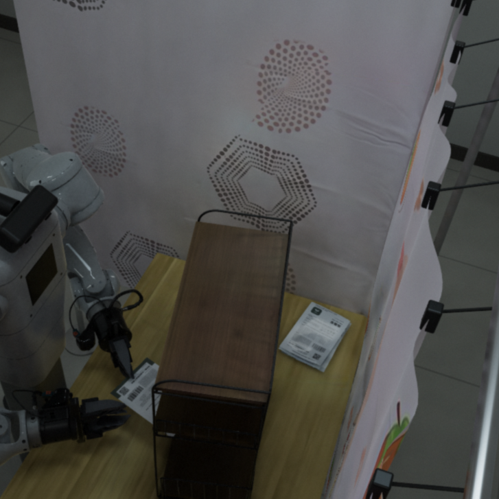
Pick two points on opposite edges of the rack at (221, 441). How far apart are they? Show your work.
Actual size ≈ 19.1 cm
Opposite edges: (163, 350), (275, 366)
Size in the image = sqrt((275 - 163)^2 + (366 - 350)^2) = 113 px
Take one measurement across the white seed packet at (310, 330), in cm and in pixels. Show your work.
Actual size ≈ 11.2 cm
Opposite edges: (297, 321), (333, 346)
Size in the image = sqrt((333 - 297)^2 + (346 - 321)^2) = 44 px
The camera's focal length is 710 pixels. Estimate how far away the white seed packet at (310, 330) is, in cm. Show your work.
Depth = focal length * actual size / size in the image = 710 * 11.2 / 44 = 180.7 cm
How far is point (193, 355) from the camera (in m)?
1.20
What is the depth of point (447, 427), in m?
2.49
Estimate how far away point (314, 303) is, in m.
1.83
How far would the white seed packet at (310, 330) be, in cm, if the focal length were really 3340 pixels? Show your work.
Depth = focal length * actual size / size in the image = 3340 * 11.2 / 44 = 850.2 cm
